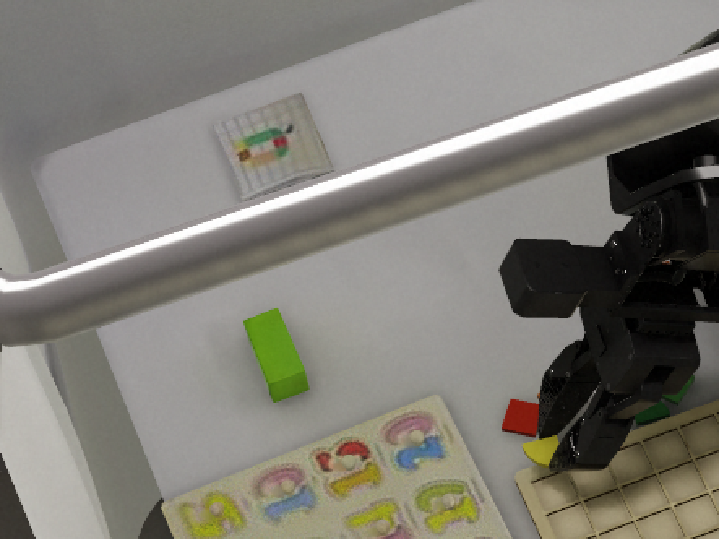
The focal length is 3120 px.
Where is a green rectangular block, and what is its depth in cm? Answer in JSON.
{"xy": [281, 377], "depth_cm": 235.4}
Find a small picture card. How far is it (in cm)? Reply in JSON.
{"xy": [278, 127], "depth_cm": 251.7}
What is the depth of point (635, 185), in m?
2.151
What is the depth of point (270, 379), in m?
2.354
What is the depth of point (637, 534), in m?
2.286
